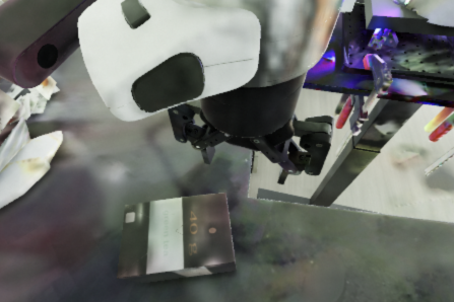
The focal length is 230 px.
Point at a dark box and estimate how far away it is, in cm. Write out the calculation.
Pixel: (161, 253)
Edge pixels: (121, 245), (231, 230)
Span in pixels = √((231 - 121)² + (245 - 230)²) = 111 px
Actual span ≈ 12.8 cm
Distance = focal length × actual span / span in pixels = 230 × 12.8 / 111 = 26.5 cm
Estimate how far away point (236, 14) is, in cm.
8.1
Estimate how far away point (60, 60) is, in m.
0.17
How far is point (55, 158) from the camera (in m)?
0.44
